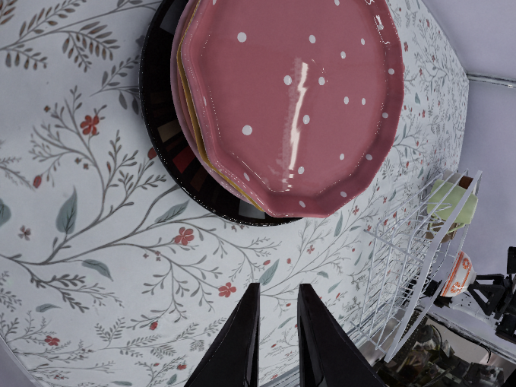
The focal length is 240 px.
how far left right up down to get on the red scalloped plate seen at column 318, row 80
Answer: Right by 26 millimetres / up by 78 millimetres
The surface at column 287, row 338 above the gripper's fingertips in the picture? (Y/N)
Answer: N
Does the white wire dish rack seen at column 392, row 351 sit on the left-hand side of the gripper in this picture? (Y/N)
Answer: N
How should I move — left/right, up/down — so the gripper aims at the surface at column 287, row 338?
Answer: Right by 7 millimetres / down by 254 millimetres
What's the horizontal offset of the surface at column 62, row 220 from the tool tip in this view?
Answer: Left by 142 millimetres
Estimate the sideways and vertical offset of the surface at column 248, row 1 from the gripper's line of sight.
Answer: Left by 16 millimetres / up by 126 millimetres
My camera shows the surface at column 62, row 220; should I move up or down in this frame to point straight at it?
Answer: Up
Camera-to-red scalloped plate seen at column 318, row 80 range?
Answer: 146 millimetres
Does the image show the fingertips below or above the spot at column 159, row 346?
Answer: Above
